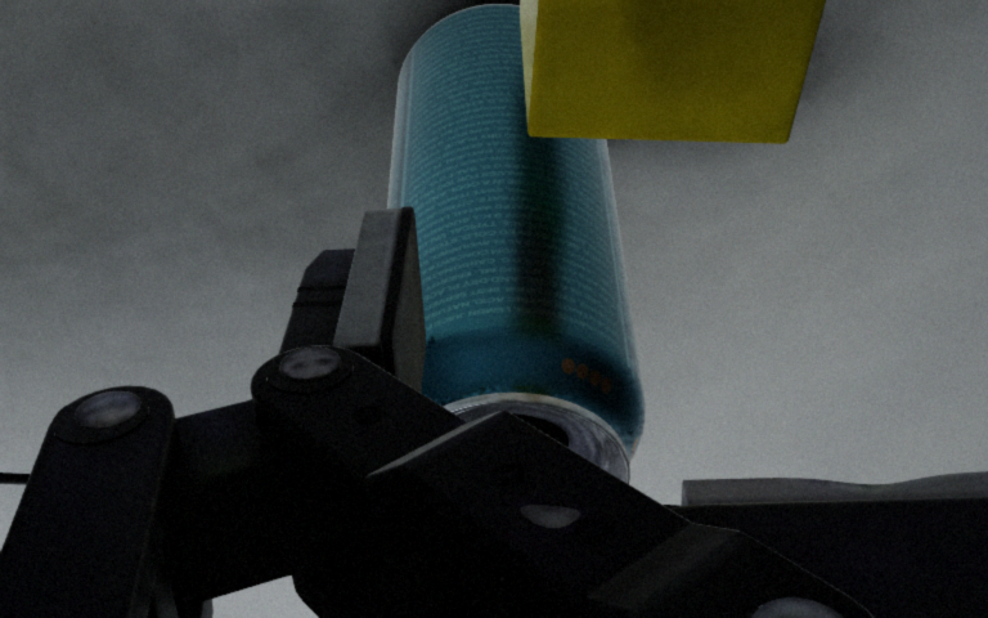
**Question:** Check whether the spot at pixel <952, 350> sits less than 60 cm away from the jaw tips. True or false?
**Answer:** true

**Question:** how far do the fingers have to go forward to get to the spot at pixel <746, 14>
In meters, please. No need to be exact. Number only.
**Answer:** 0.05

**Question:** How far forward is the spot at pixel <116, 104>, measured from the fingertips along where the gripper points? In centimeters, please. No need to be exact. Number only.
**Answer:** 21

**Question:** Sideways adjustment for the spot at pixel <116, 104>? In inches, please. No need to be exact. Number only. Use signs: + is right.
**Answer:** -6

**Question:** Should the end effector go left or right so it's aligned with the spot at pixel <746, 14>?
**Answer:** right

